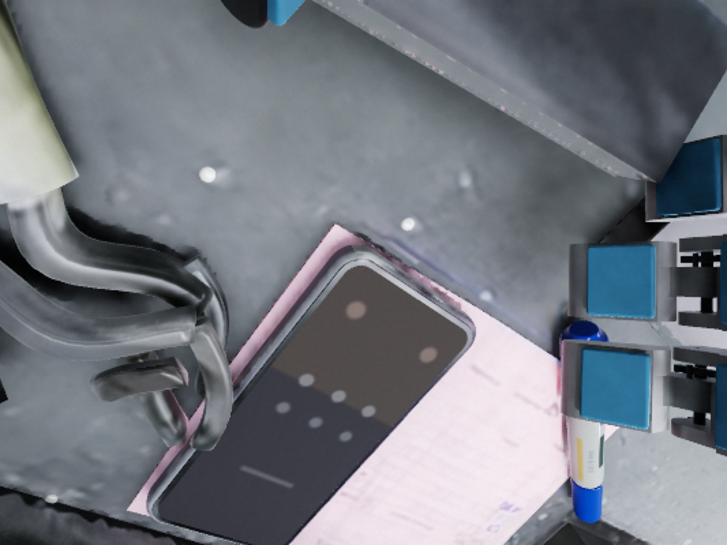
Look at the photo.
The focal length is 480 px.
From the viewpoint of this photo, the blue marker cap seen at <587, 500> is 0.271 m away.
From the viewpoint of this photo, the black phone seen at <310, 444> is 0.204 m away.
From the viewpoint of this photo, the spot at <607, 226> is 0.212 m away.
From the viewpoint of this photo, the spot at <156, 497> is 0.196 m away.
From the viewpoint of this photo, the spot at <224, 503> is 0.206 m away.
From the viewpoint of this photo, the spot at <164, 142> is 0.150 m away.
